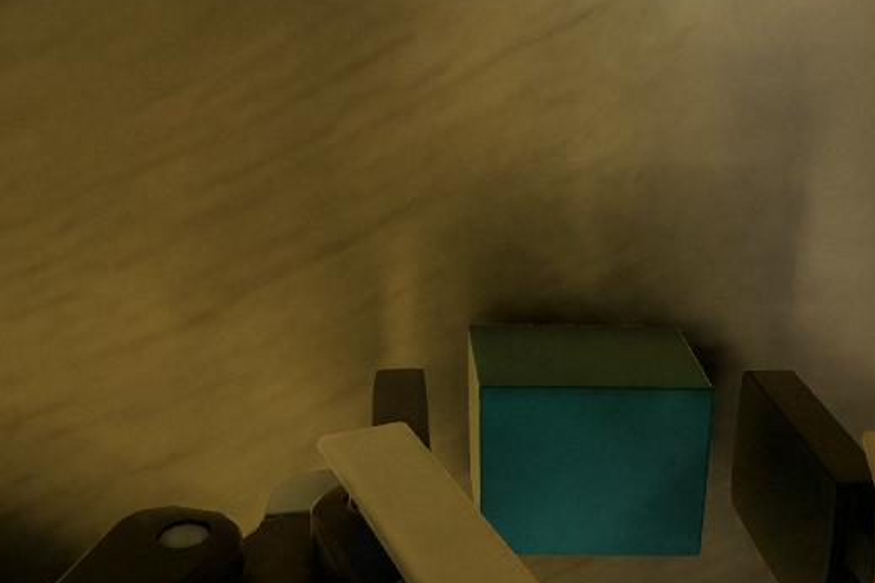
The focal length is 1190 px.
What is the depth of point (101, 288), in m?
0.178
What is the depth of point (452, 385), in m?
0.185
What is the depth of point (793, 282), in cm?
18.0
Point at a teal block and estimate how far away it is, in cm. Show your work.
Pixel: (557, 403)
Opposite edges: (470, 438), (709, 441)
Apparent size = sqrt((709 - 470)**2 + (441 - 438)**2) = 239 px
Actual size ~ 3.3 cm
Depth = focal length * actual size / apparent size = 1190 * 3.3 / 239 = 16.4 cm
